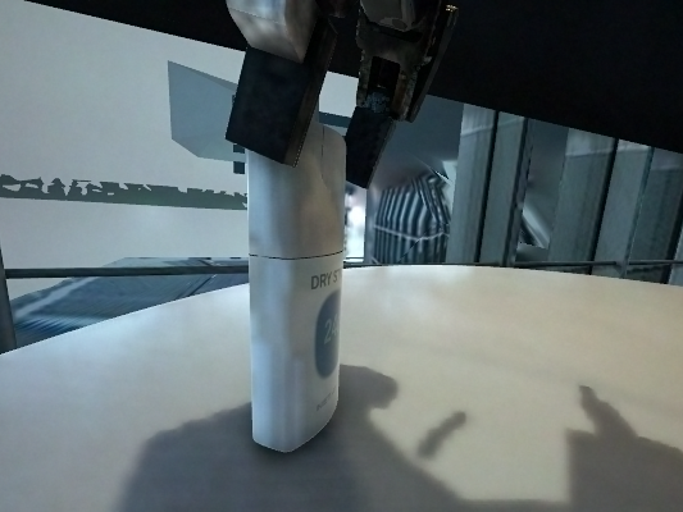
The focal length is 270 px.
What's the range from the camera to the white container located at column 288, row 305?
9.3 centimetres
Estimate the distance between the camera and the spot at pixel column 200, row 434.
11.3 centimetres
How far back from the lens is the spot at pixel column 59, row 350?
18.0 centimetres
Say whether the spot at pixel column 208, row 337 is located less than 48 centimetres from the camera that shot this. True or false?
true
Depth of the spot at pixel column 86, row 342 from the viewer?
19.0 centimetres
I want to know how far the spot at pixel column 397, row 342 is from the camera.
19.1 centimetres
